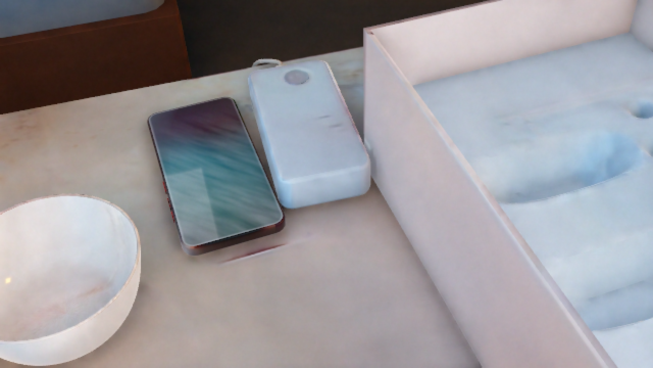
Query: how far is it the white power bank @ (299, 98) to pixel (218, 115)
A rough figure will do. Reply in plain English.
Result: From the white power bank @ (299, 98) to pixel (218, 115) it is 7 cm.
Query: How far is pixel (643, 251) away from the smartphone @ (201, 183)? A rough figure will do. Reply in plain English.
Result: The estimated distance from the smartphone @ (201, 183) to pixel (643, 251) is 31 cm.
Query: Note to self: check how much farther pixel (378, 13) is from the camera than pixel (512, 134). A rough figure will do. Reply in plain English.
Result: Subtracting the depth of pixel (512, 134) from that of pixel (378, 13) gives 166 cm.
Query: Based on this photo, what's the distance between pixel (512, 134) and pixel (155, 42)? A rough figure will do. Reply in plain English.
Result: The segment joining pixel (512, 134) and pixel (155, 42) has a length of 134 cm.
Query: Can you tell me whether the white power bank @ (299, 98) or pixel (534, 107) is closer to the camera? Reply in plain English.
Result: For the white power bank @ (299, 98) versus pixel (534, 107), closer to the camera is pixel (534, 107).
